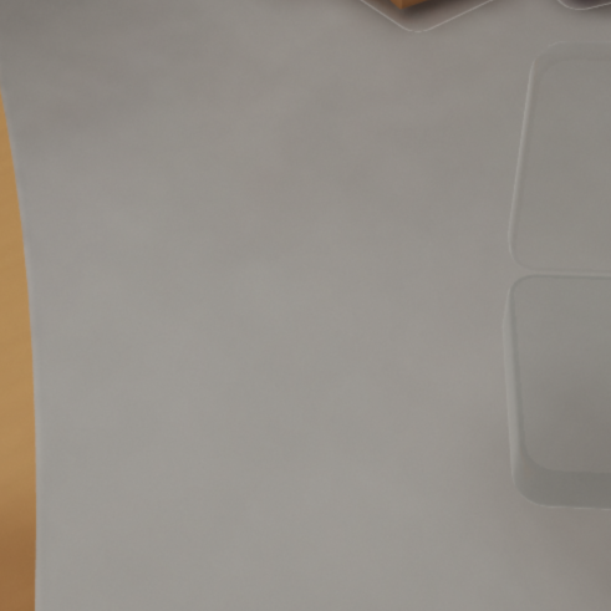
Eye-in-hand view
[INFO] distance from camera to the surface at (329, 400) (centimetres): 21.0
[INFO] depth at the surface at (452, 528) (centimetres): 18.8
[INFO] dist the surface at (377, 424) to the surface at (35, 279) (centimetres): 9.4
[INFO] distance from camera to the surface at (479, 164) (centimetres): 26.0
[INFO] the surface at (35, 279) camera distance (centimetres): 23.9
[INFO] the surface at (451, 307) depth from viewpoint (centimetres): 22.6
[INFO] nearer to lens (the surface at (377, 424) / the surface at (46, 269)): surface at (377, 424)
